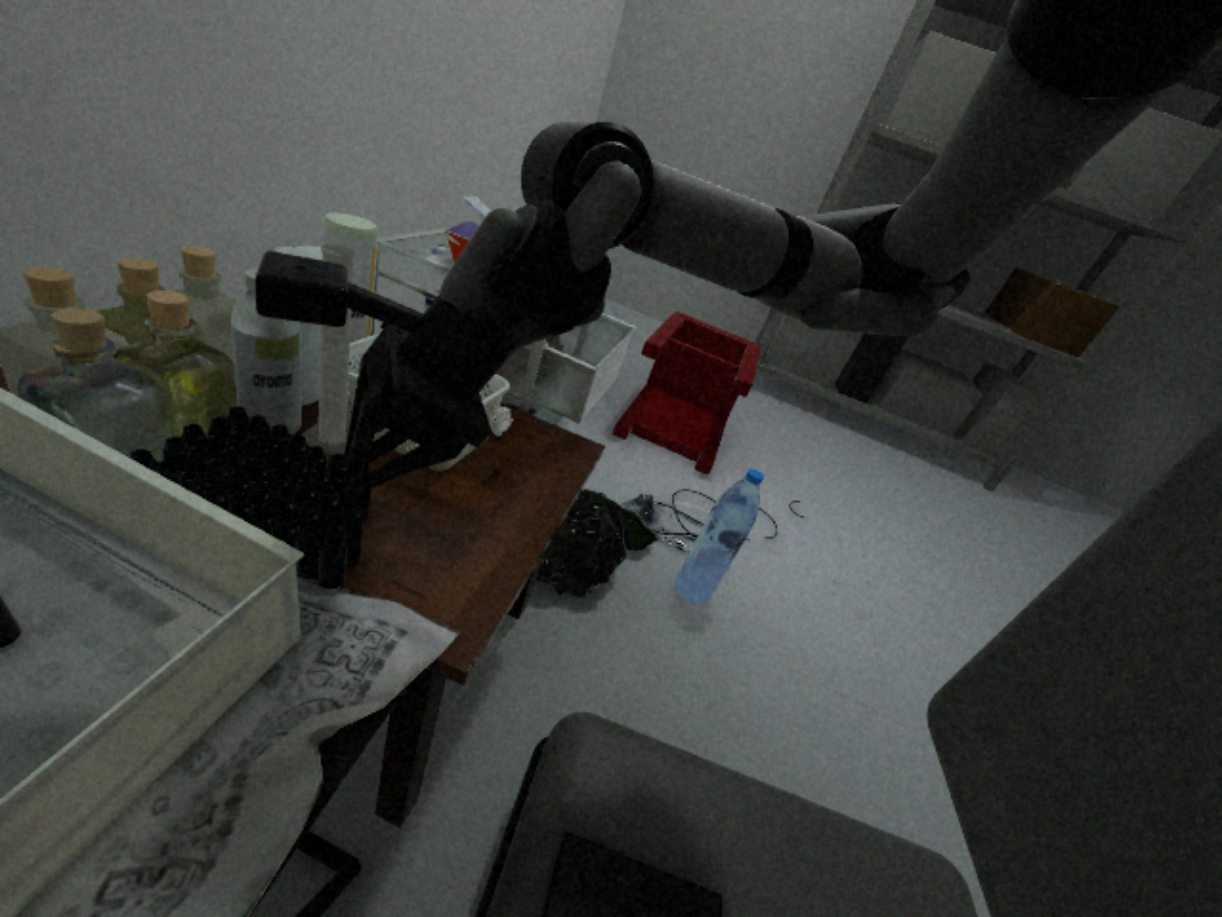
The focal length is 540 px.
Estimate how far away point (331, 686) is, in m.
0.364
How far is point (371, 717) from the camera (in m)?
0.360
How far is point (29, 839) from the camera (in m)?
0.237
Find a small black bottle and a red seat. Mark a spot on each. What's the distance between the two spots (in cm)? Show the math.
Small black bottle: pixel (337, 558), depth ≈ 40.4 cm
Red seat: pixel (684, 390), depth ≈ 176.1 cm
Difference across the image ≈ 53.7 cm
Depth difference = 176.1 − 40.4 = 135.7 cm
Distance = √(difference across the image² + depth difference²) = √(53.7² + 135.7²) = 145.9 cm
